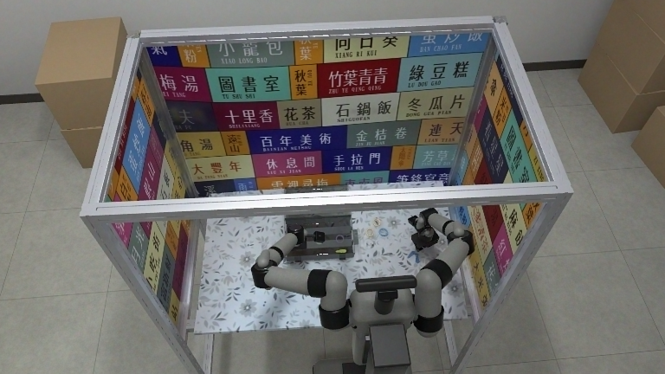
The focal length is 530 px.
(1) Measure the straight-line distance from the point at (319, 287) to the point at (281, 219). I need it in feet. Round it.
Solution: 3
(2) Would the point at (287, 293) be more than 18 ft from the camera in this shot?
Solution: No
(3) Please verify whether the lens is less than 7.3 ft from the point at (373, 342).
Solution: Yes
(4) Please determine whether the point at (121, 208) is closer to the camera than the point at (337, 311).
Solution: Yes
(5) Estimate depth: the point at (319, 287). I need it in feet. Round it.
Solution: 5
